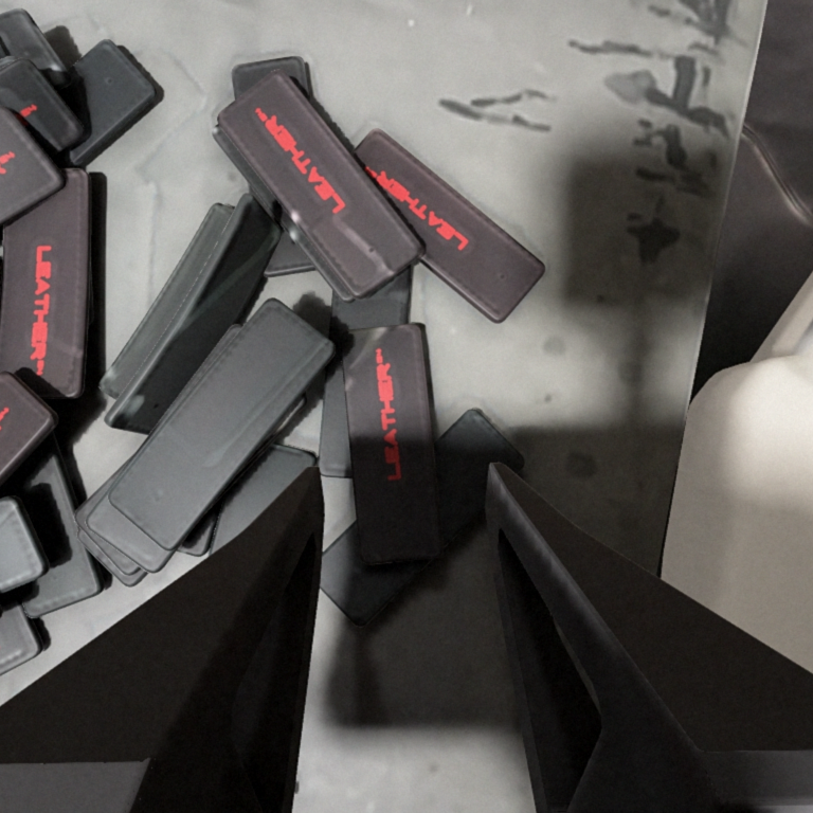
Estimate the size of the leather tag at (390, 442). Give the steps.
Actual size ≈ 6.4 cm
Edge pixels: (379, 327), (402, 560)
Apparent size = √((402 - 379)² + (560 - 327)²) = 234 px
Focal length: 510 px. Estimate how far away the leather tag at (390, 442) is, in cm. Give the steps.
Distance from the camera = focal length · actual size / apparent size = 510 · 6.4 / 234 = 13.9 cm
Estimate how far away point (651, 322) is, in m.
0.146
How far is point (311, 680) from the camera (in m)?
0.139
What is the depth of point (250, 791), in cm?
6.7
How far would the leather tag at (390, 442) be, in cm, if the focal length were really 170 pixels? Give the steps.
Distance from the camera = focal length · actual size / apparent size = 170 · 6.4 / 234 = 4.6 cm
